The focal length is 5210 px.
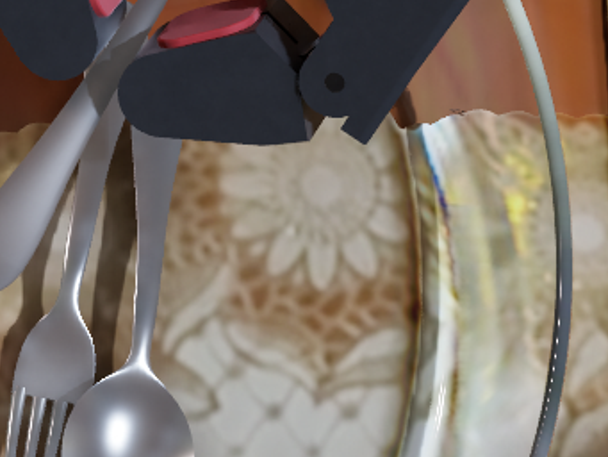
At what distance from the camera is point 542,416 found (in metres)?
1.59

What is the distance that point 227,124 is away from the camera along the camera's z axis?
4.959 feet

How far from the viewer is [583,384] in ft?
5.43

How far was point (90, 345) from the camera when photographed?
1635 mm

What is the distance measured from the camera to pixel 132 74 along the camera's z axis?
151.2 centimetres
